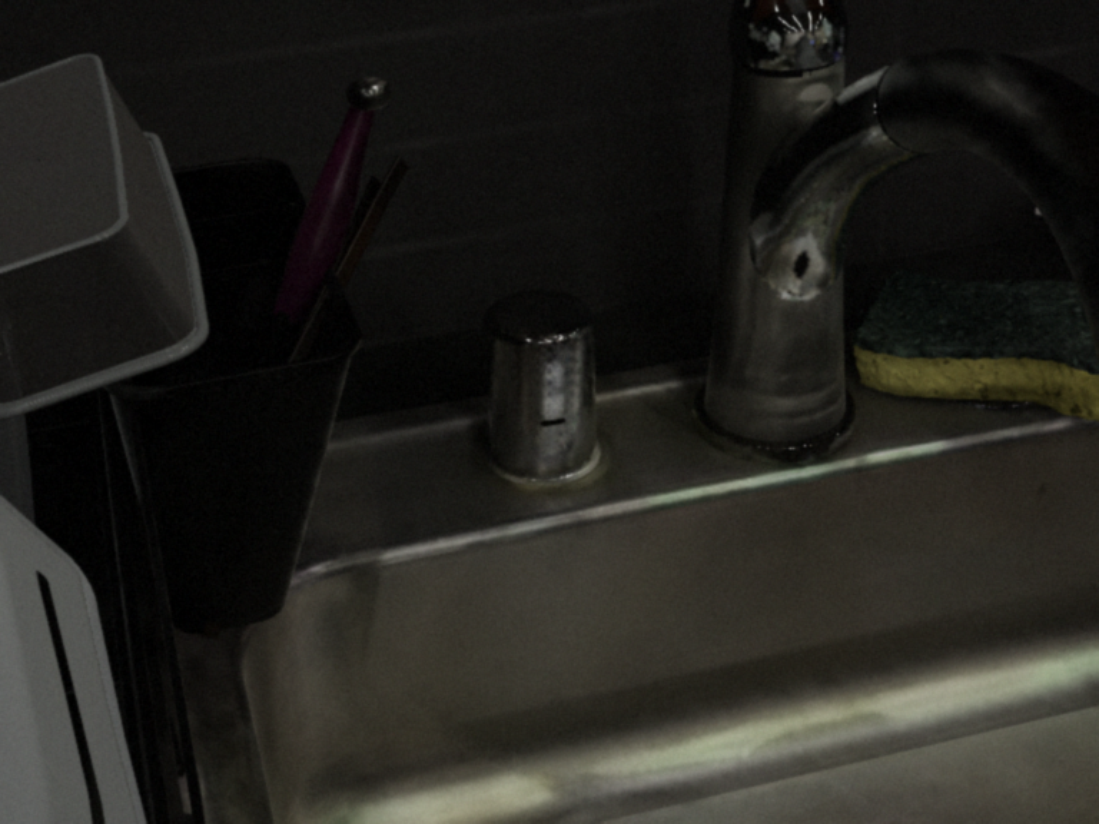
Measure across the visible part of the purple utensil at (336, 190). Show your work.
Actual size ≈ 8.0 cm
Opposite edges: (290, 321), (376, 77)
Size in the image = √((376 - 290)² + (321 - 77)²) = 259 px
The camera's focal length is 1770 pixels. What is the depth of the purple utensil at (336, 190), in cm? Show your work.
Depth = focal length × actual size / size in the image = 1770 × 8.0 / 259 = 54.7 cm
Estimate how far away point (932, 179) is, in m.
0.840
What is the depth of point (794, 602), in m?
0.731
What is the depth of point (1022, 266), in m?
0.845
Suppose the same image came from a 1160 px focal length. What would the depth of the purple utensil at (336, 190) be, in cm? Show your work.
Depth = focal length × actual size / size in the image = 1160 × 8.0 / 259 = 35.8 cm
